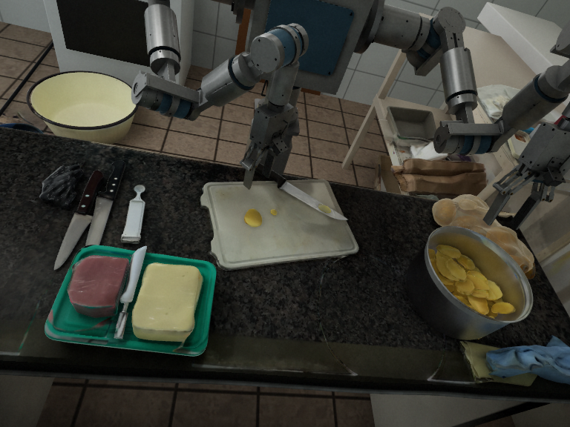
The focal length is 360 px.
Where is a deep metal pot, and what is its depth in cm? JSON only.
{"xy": [466, 240], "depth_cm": 91.5}
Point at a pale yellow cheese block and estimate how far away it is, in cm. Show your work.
Position in the image: (159, 285)
Edge pixels: (159, 341), (173, 264)
Size in the image = sqrt((173 - 159)^2 + (341 - 264)^2) = 78 px
Real size ≈ 14.5 cm
Distance = focal length * real size / size in the image = 360 * 14.5 / 78 = 66.9 cm
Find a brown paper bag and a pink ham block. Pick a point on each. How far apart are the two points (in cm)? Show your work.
Brown paper bag: at (423, 176), depth ≈ 165.5 cm
Pink ham block: at (93, 277), depth ≈ 63.2 cm
Difference in the image plane ≈ 102.7 cm
Depth difference = 165.5 - 63.2 = 102.3 cm
Straight-line distance = sqrt(difference in the image plane^2 + depth difference^2) = sqrt(102.7^2 + 102.3^2) = 145.0 cm
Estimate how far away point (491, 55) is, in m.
1.702
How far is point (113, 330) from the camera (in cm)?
61.2
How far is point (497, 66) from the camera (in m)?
1.620
